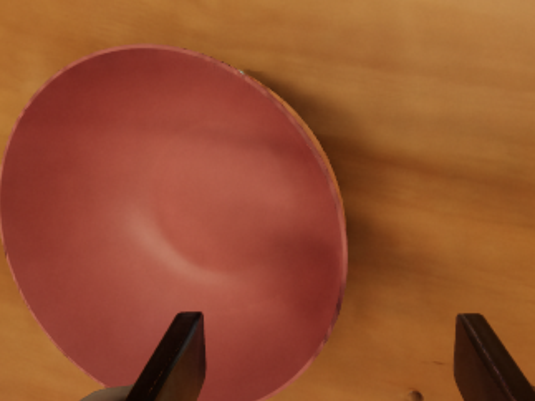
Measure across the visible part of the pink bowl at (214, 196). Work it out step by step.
Physical span ≈ 17.2 cm
Opposite edges: (0, 170), (345, 283)
Span in pixels = sqrt((345 - 0)^2 + (283 - 170)^2) = 363 px
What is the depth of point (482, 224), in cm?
21.1
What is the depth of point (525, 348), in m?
0.216
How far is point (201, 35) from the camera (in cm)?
22.7
